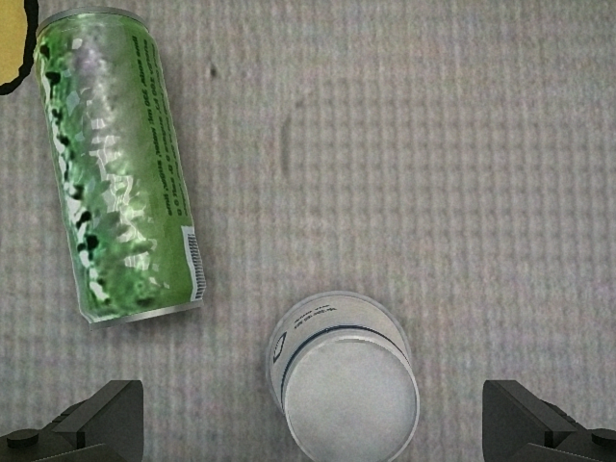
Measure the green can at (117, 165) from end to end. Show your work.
Actual size ≈ 13.9 cm
Opposite edges: (88, 6), (146, 318)
Apparent size = sqrt((146 - 88)^2 + (318 - 6)^2) = 317 px
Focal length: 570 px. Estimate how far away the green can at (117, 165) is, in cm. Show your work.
Distance = focal length * actual size / apparent size = 570 * 13.9 / 317 = 25.0 cm
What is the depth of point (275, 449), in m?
0.288
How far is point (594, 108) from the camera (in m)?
0.300
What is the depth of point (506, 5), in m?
0.305
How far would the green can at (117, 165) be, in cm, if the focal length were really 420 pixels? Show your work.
Distance = focal length * actual size / apparent size = 420 * 13.9 / 317 = 18.4 cm
